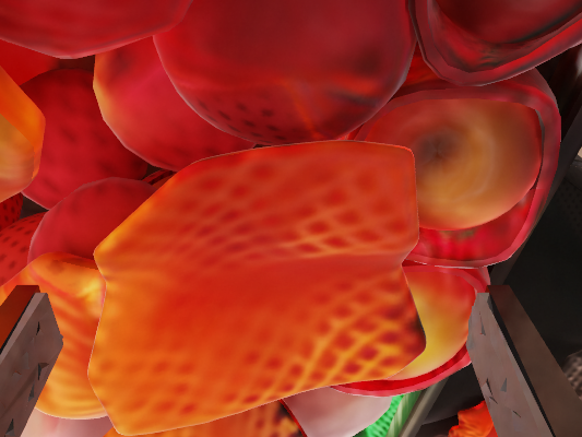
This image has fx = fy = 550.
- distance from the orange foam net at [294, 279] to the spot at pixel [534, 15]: 9.5 centimetres
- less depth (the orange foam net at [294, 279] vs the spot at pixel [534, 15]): The spot at pixel [534, 15]
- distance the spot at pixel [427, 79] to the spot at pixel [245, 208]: 6.9 centimetres
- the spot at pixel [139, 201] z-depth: 17.5 centimetres
